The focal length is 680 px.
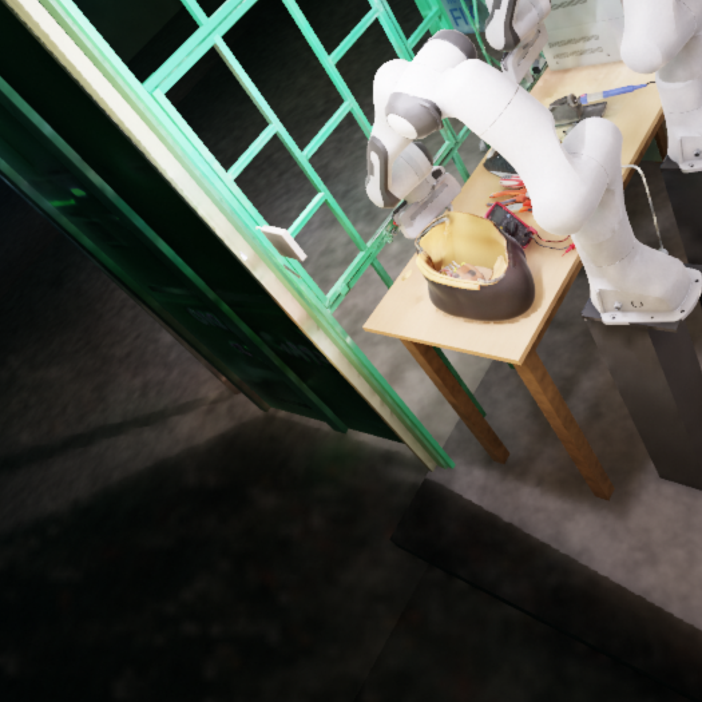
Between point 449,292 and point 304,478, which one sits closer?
point 449,292

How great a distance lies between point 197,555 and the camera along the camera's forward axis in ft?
9.480

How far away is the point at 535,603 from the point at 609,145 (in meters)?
1.324

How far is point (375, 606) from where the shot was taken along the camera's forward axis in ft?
7.551

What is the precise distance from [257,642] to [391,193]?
1.718m

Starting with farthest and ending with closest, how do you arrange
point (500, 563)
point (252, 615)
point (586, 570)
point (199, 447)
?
1. point (199, 447)
2. point (252, 615)
3. point (500, 563)
4. point (586, 570)

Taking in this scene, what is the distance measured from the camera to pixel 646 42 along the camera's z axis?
1.338 meters

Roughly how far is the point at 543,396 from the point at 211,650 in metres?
1.666

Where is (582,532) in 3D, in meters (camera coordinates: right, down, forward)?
(0.685, 0.538, 2.008)

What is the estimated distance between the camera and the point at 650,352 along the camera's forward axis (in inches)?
58.01

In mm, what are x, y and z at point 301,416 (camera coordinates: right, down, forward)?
(-225, 298, 3077)

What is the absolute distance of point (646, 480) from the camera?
200.1 centimetres

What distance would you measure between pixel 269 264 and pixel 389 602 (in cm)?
124.2

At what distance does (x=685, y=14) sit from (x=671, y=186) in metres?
0.440

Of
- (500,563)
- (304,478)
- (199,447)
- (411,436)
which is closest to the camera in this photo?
(500,563)

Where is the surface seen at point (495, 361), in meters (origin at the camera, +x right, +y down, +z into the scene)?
(0.552, 0.041, 2.580)

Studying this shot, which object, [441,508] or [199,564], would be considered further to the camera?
[199,564]

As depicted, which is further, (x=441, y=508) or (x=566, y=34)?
(x=441, y=508)

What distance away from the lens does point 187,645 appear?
8.607ft

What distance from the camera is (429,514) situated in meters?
2.323

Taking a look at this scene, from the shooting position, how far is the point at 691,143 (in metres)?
1.536

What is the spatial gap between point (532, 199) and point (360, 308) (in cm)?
212.9

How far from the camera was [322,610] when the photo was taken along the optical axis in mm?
2400
